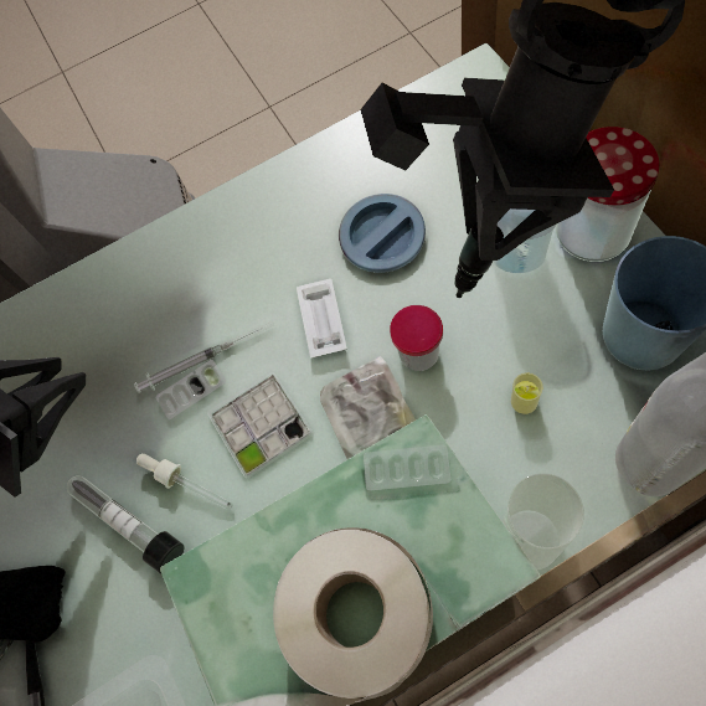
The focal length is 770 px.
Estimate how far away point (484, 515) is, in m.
0.557
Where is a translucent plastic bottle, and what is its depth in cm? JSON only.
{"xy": [655, 463], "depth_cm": 57.5}
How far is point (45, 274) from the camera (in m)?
1.082
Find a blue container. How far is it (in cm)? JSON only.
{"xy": [681, 293], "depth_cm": 69.7}
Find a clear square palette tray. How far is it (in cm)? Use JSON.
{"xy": [253, 424], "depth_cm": 73.6}
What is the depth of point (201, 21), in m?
2.017
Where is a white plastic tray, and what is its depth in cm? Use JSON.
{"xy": [325, 317], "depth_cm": 77.1}
